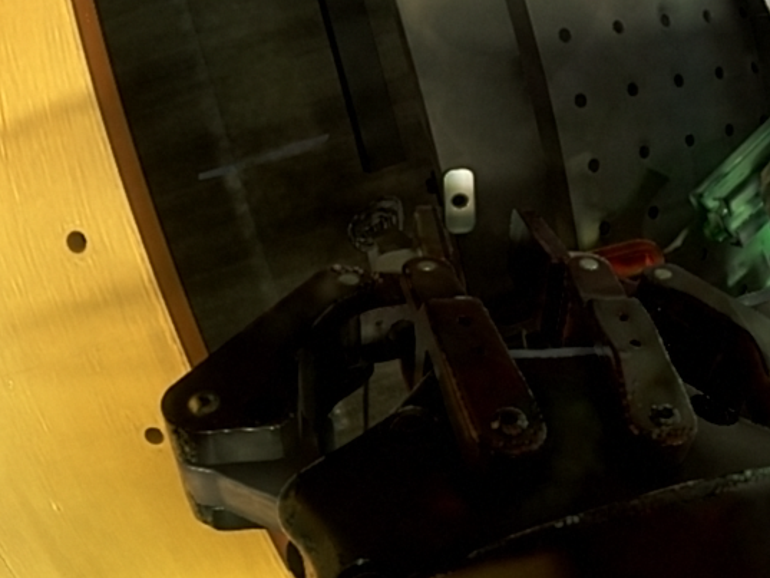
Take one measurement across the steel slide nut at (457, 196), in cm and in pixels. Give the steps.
Physical size ~ 2.4 cm
Endpoints: (457, 167), (459, 232)
Size in the image = sqrt((459 - 457)**2 + (232 - 167)**2) = 65 px
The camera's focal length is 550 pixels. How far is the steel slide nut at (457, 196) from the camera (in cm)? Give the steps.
Distance from the camera = focal length * physical size / size in the image = 550 * 2.4 / 65 = 20.3 cm
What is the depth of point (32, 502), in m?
0.200
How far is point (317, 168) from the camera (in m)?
1.038
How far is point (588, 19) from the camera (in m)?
0.187
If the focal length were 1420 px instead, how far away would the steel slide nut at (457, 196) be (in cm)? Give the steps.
Distance from the camera = focal length * physical size / size in the image = 1420 * 2.4 / 65 = 52.4 cm
